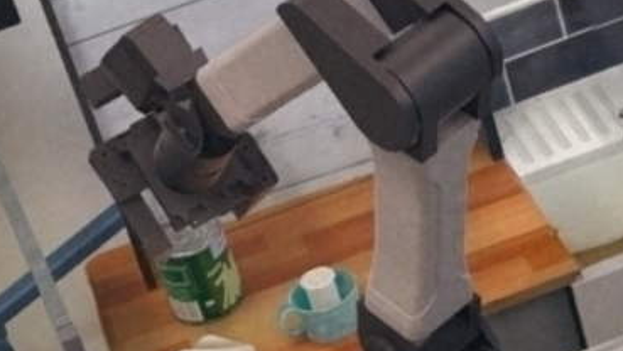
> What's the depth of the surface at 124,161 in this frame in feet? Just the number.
6.0
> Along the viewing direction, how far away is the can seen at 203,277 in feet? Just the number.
6.3
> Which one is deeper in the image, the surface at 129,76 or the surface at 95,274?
surface at 95,274
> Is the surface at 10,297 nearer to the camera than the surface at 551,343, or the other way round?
surface at 551,343
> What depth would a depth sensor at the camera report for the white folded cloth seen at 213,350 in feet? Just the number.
6.3
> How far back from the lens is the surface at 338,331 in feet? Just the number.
6.2
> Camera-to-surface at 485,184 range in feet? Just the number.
6.6
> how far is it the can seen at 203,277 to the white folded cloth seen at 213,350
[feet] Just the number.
0.2
